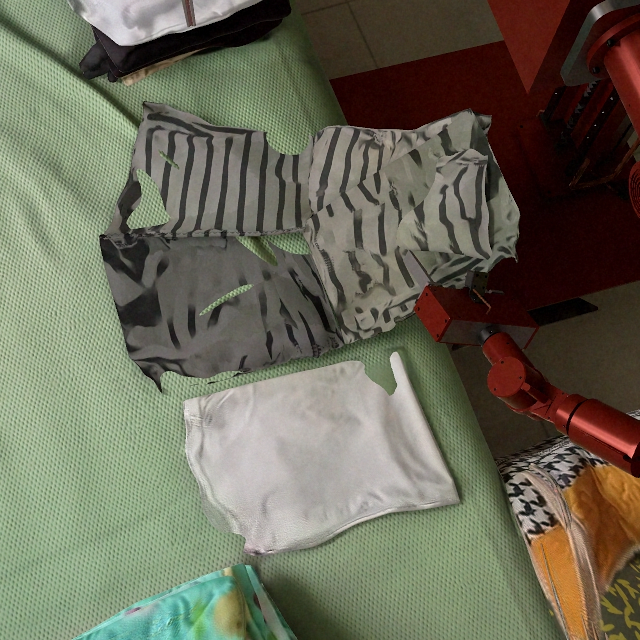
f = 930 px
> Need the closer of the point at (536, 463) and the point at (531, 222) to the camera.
the point at (536, 463)
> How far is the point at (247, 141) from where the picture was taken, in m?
approx. 1.55 meters
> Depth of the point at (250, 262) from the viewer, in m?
approx. 1.48 meters
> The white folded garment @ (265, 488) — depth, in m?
approx. 1.34 meters
